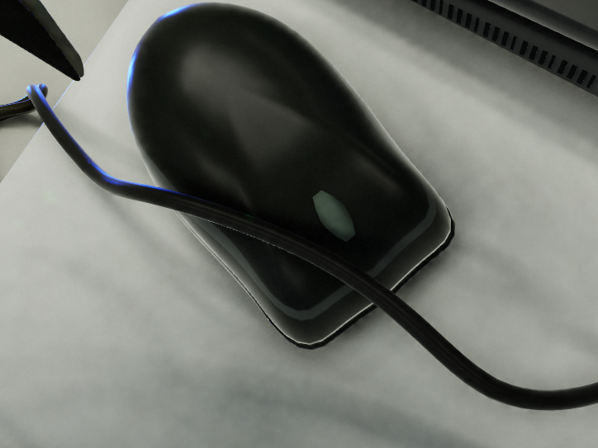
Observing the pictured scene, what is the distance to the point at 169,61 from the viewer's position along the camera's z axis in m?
0.158

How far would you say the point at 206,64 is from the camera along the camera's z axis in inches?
6.14

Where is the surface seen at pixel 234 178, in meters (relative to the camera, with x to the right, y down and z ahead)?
(-0.015, -0.010, 0.149)

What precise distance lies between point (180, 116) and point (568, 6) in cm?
9.5

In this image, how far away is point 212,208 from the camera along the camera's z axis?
143 mm

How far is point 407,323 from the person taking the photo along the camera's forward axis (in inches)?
5.00

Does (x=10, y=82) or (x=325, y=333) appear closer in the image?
(x=325, y=333)

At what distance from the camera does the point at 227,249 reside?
6.13 inches

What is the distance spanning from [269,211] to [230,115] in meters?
0.025

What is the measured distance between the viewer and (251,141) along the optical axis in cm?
14.9

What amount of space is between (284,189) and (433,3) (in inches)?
2.92

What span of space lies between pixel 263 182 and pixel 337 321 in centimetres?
3.9

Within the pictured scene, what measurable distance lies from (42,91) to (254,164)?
12.6cm

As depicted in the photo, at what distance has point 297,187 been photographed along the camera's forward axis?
0.148 metres

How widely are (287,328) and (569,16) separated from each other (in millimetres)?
99

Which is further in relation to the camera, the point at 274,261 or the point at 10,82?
the point at 10,82

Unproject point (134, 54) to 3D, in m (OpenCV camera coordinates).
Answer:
(-0.043, -0.044, 0.169)

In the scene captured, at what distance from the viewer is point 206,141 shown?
15.1cm

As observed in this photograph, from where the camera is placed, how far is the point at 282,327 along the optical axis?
0.517ft

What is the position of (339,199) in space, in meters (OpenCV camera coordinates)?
(0.009, -0.006, 0.149)
